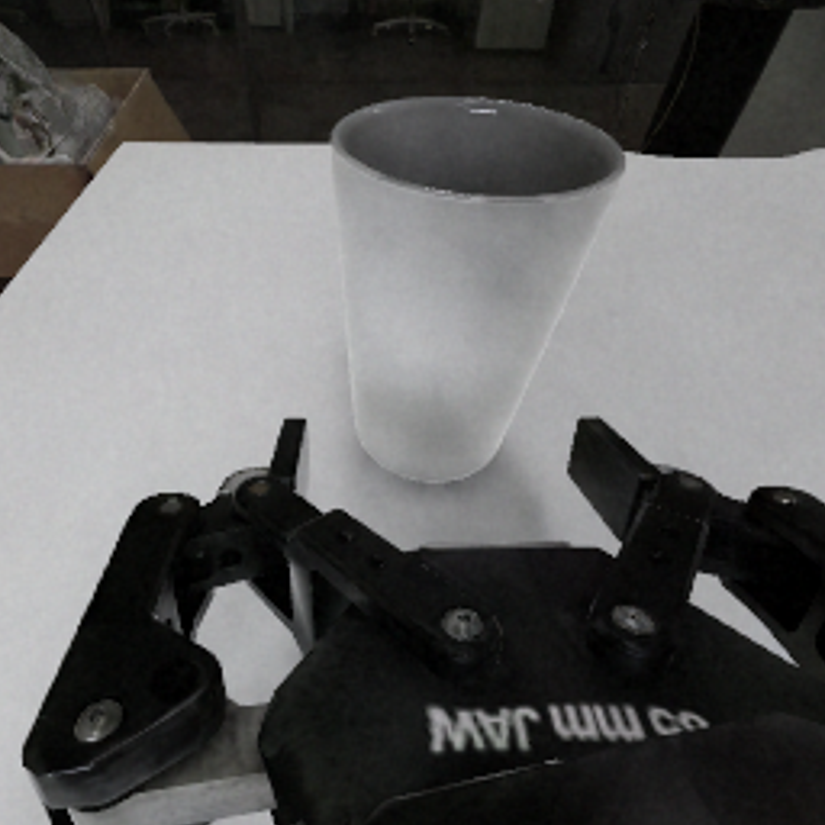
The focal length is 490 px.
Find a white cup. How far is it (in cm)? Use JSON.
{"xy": [481, 246], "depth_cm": 12.4}
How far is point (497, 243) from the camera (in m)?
0.124
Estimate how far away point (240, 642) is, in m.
0.168
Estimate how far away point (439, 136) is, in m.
0.178
